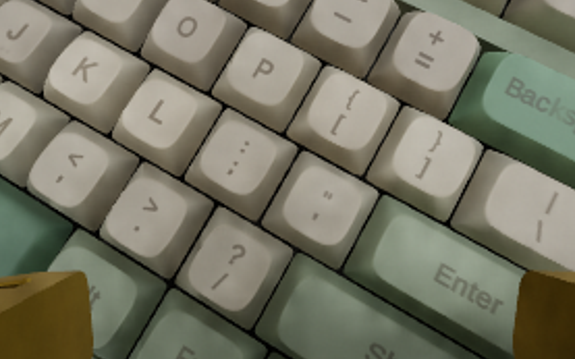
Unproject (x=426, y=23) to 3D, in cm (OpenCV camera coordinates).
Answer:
(2.8, -3.2, 10.7)

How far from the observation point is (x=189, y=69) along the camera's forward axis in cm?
11.1

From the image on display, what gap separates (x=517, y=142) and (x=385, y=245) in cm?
3.4

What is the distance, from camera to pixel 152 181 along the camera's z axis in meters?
0.11

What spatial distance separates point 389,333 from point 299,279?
0.02 m

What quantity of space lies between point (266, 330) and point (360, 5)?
0.220 feet

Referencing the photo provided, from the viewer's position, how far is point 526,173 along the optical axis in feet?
0.35

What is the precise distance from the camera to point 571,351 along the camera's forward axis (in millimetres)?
67

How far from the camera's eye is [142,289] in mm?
104

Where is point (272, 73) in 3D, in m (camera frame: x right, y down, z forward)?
(-0.003, -0.022, 0.109)

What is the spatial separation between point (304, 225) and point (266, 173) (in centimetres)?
1.2

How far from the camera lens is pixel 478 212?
0.346ft

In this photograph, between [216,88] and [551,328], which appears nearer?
[551,328]

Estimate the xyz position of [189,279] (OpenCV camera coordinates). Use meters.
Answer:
(-0.019, 0.018, 0.101)

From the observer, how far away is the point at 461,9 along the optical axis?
4.53 inches

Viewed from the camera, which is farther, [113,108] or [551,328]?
[113,108]

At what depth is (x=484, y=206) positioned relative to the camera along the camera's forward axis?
0.343ft

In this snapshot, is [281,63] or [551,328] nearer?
[551,328]

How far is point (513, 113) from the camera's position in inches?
4.15

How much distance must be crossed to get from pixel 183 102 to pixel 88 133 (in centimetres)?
2.2

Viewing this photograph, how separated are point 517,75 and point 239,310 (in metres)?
0.07
